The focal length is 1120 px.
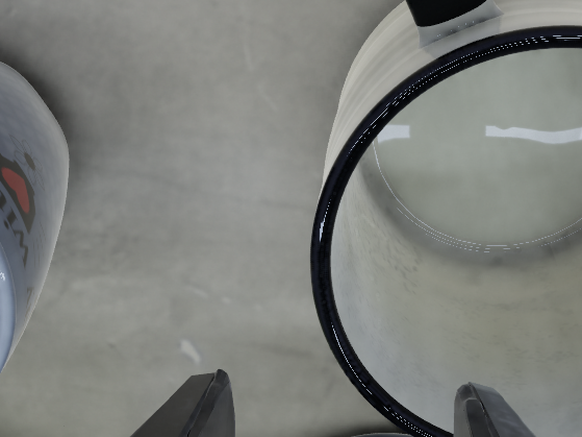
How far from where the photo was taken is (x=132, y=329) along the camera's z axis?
321mm

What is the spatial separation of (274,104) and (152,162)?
0.121ft

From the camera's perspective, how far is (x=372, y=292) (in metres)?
0.250

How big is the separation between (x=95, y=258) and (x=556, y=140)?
129mm

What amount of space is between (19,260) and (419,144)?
111 millimetres

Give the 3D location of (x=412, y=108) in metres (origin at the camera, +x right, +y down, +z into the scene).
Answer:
(0.031, -0.028, 0.282)

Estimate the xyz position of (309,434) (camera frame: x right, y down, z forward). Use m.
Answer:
(0.006, 0.063, 0.331)

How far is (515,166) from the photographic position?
0.939 ft

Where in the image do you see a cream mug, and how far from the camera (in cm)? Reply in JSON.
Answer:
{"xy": [534, 146], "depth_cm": 28.4}

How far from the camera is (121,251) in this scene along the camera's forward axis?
0.311 m

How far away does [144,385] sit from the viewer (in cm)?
32.8

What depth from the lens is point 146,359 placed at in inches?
12.78

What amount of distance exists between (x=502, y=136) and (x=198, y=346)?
0.106m

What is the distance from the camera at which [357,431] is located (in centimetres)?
33.0

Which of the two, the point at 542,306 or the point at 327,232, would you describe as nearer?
the point at 327,232

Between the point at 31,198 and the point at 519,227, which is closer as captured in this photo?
the point at 31,198

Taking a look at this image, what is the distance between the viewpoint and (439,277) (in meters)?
0.282

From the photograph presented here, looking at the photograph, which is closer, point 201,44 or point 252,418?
point 201,44
